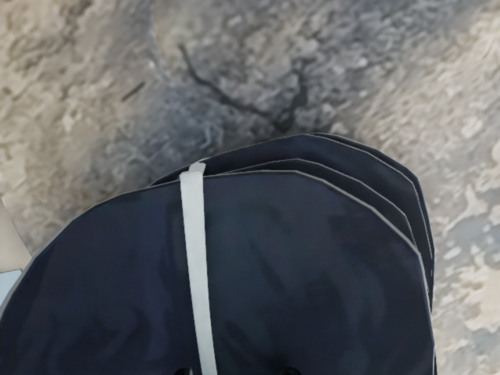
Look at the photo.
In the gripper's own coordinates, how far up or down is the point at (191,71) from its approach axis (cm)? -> Up by 7.1 centimetres
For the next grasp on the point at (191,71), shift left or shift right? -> Left
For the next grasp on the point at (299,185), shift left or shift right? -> Right
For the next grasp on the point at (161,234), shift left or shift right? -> Left
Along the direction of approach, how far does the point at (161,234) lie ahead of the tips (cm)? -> 0.9 centimetres
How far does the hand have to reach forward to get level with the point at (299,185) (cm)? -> 0.6 centimetres
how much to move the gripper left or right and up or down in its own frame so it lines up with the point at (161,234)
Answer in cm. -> Left by 1.6 centimetres and up by 3.7 centimetres
